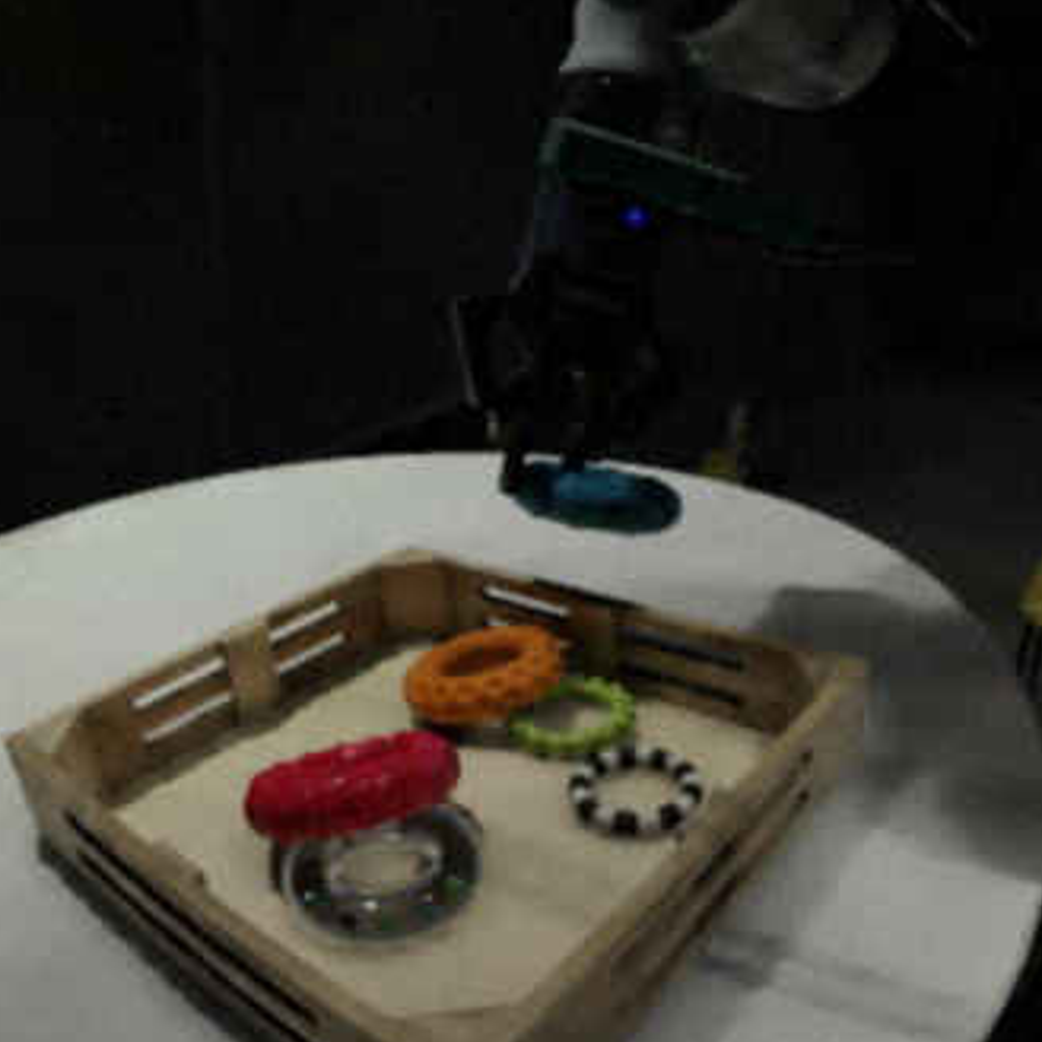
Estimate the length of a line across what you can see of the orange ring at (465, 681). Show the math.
Actual span: about 8.7 cm
Edges: (407, 700), (565, 648)
Apparent span = sqrt((565 - 407)^2 + (700 - 648)^2) = 166 px
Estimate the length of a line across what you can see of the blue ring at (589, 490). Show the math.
Actual span: about 8.9 cm
Edges: (518, 488), (682, 510)
Apparent span = sqrt((682 - 518)^2 + (510 - 488)^2) = 165 px
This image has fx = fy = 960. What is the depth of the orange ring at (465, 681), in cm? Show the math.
Depth = focal length * actual span / apparent span = 960 * 8.7 / 166 = 50.3 cm
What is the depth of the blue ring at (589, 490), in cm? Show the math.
Depth = focal length * actual span / apparent span = 960 * 8.9 / 165 = 51.8 cm
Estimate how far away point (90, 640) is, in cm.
58.8
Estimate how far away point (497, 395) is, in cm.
49.1
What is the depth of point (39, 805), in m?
0.371
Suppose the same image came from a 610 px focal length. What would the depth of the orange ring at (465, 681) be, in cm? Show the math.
Depth = focal length * actual span / apparent span = 610 * 8.7 / 166 = 32.0 cm
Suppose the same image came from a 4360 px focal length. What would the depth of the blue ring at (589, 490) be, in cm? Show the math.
Depth = focal length * actual span / apparent span = 4360 * 8.9 / 165 = 235.2 cm
